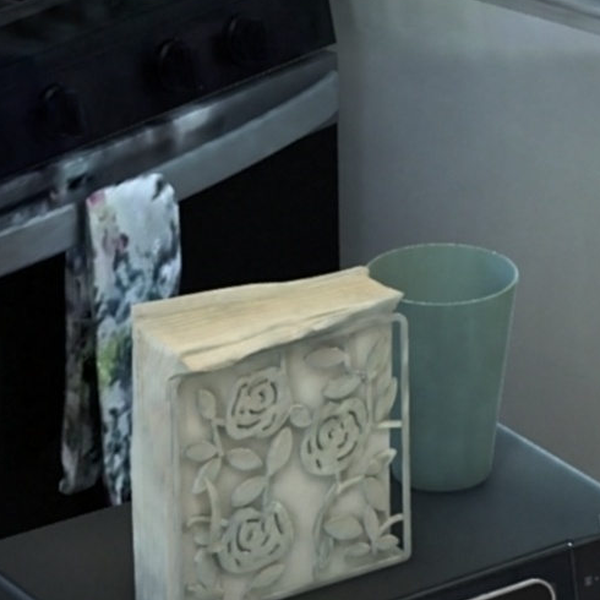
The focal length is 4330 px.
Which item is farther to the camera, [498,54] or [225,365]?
[498,54]

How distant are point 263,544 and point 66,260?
4.857 feet

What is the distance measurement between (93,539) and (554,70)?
163.9cm

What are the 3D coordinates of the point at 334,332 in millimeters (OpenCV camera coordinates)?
(19, 18, 2397)

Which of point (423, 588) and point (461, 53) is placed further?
point (461, 53)

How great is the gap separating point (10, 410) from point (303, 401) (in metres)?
1.55

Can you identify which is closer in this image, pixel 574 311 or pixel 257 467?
pixel 257 467

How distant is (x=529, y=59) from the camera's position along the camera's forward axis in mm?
4094

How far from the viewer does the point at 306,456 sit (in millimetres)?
2414

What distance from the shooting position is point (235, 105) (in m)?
4.06

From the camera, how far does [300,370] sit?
7.865 feet

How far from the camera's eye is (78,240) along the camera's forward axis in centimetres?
386.9

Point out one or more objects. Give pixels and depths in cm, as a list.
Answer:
- napkin holder [377, 495]: 245.3 cm

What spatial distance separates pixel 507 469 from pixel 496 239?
161.4 cm

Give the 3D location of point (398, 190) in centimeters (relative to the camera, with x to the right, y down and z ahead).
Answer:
(9.7, -10.8, 426.8)

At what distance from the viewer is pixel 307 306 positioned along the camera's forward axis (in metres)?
2.40

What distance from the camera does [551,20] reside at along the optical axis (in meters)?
4.05

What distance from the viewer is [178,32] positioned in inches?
157.33
